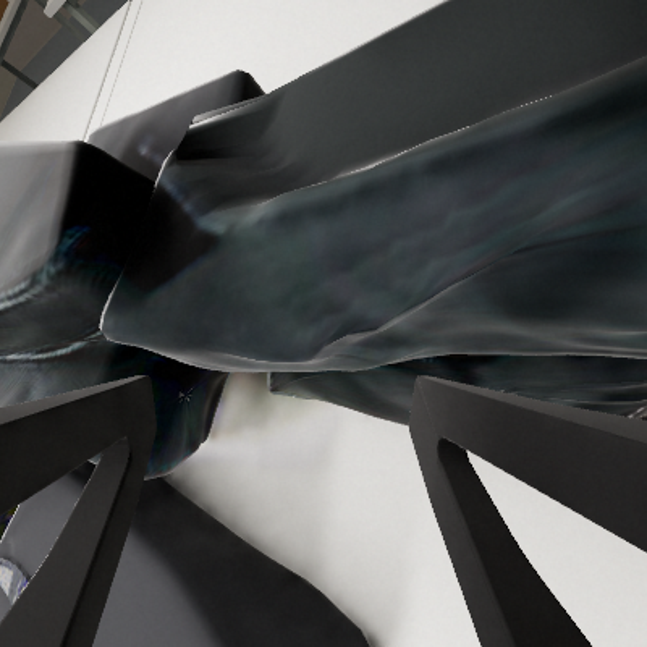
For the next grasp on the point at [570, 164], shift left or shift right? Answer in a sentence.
Relative to the end effector, the point at [570, 164] falls on the right.
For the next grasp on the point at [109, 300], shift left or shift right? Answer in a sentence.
Relative to the end effector, the point at [109, 300] falls on the left.
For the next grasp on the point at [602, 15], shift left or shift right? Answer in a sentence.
Relative to the end effector, the point at [602, 15] falls on the right.
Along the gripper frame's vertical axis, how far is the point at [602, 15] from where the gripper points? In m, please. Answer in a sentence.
For the arm to point straight at the point at [602, 15], its up/down shift in the end effector's frame is 0.093m up.
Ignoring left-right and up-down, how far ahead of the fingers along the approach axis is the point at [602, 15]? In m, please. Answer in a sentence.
Moving straight along its axis, the tool tip reaches the level of the point at [602, 15] after 0.064m.
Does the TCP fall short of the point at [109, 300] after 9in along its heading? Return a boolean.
False
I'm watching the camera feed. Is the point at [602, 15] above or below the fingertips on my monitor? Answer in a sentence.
The point at [602, 15] appears above the fingertips in the image.
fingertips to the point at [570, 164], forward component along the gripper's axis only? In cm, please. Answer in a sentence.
The along-axis distance from the fingertips to the point at [570, 164] works out to 1.2cm.
